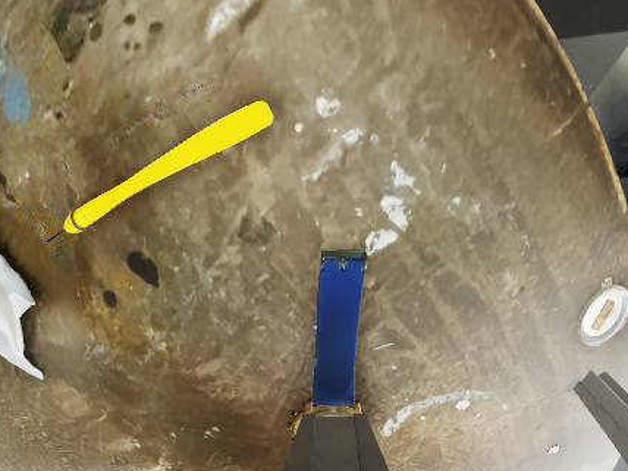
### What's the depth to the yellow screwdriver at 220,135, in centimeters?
12.0 centimeters

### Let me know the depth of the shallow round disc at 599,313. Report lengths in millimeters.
152 millimeters

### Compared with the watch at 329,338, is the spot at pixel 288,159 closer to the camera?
Yes

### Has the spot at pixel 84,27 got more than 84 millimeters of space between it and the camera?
Yes

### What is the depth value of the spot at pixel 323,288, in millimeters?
147 millimeters

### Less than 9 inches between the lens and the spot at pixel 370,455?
Yes

